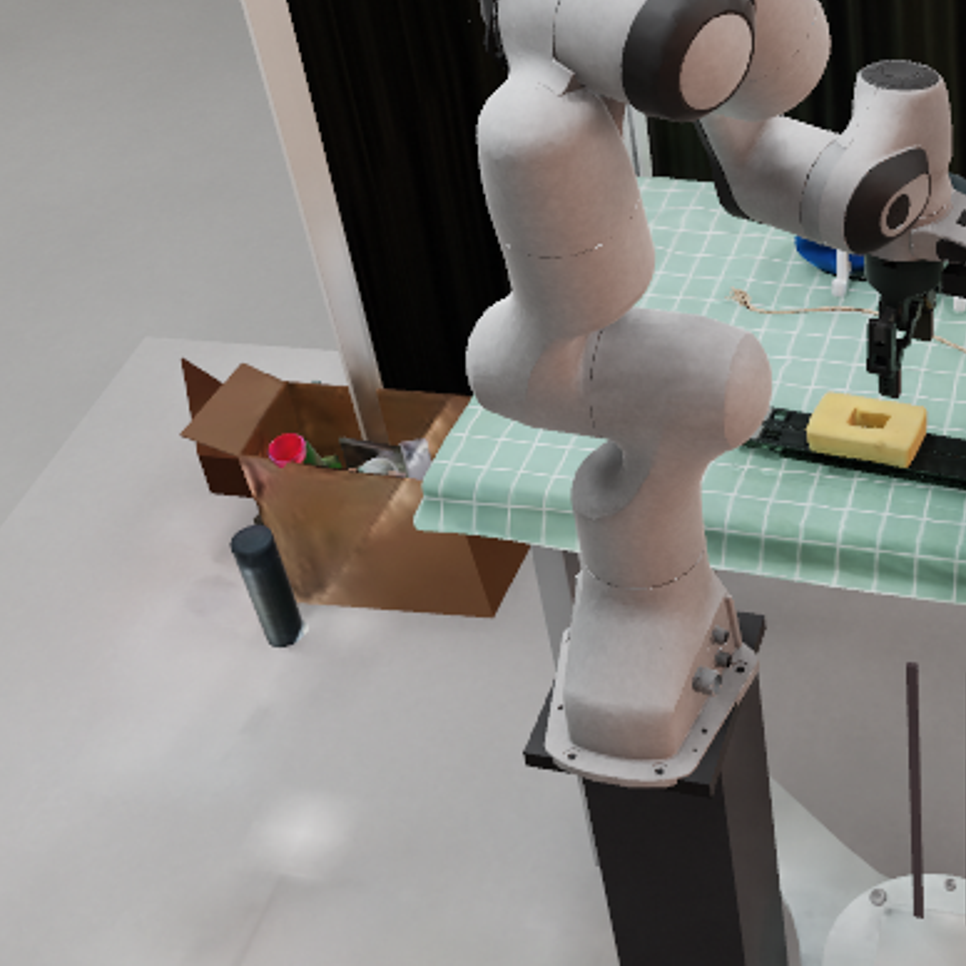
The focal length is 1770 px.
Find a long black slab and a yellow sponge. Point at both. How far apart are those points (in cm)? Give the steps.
Long black slab: pixel (959, 464), depth: about 177.8 cm
Yellow sponge: pixel (877, 424), depth: about 182.0 cm
Gap in the image plane: about 8.4 cm
Depth gap = 182.0 - 177.8 = 4.2 cm
Total distance = sqrt(gap in the image plane^2 + depth gap^2) = sqrt(8.4^2 + 4.2^2) = 9.4 cm
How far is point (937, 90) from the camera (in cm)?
153.1
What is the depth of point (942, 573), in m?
1.72
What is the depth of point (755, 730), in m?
1.74
